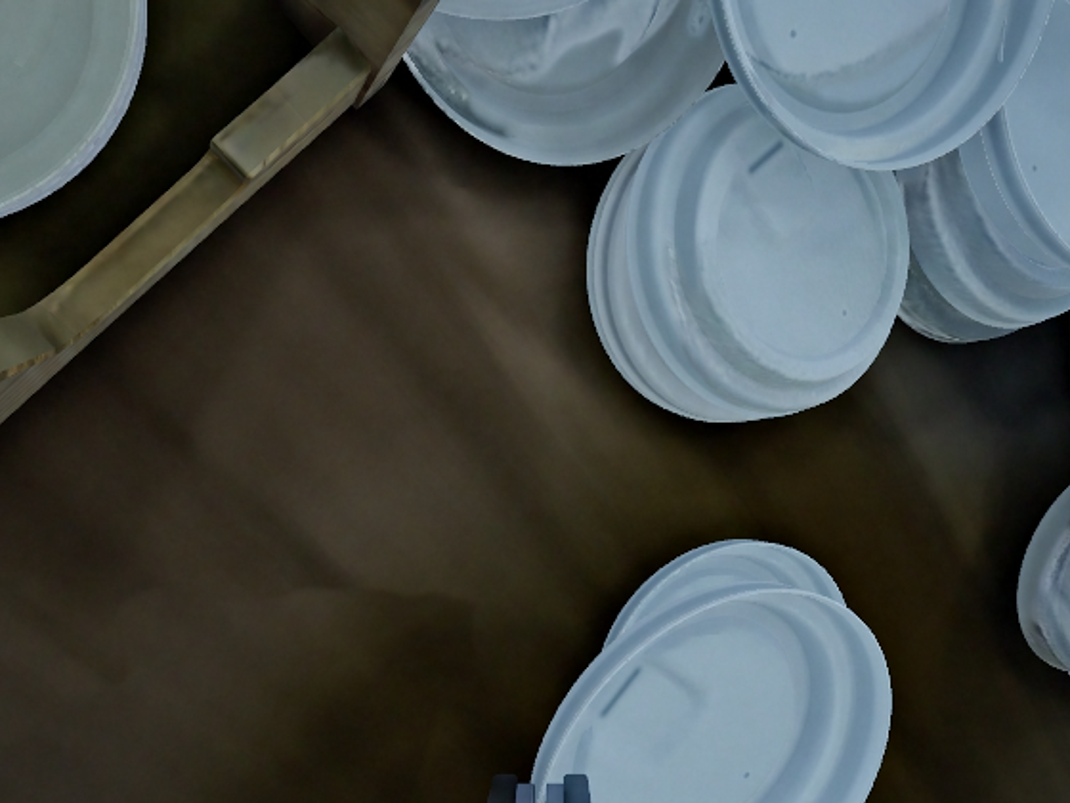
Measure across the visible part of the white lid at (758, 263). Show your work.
Actual span ≈ 7.3 cm
Edge pixels: (630, 192), (888, 335)
Span in pixels = √((888 − 630)² + (335 − 192)²) = 295 px
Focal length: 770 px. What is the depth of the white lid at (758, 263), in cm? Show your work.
Distance = focal length × actual span ÷ span in pixels = 770 × 7.3 ÷ 295 = 19.1 cm
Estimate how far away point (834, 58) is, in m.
0.164
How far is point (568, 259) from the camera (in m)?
0.190
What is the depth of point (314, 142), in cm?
16.4
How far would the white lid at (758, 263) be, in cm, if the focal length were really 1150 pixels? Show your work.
Distance = focal length × actual span ÷ span in pixels = 1150 × 7.3 ÷ 295 = 28.5 cm
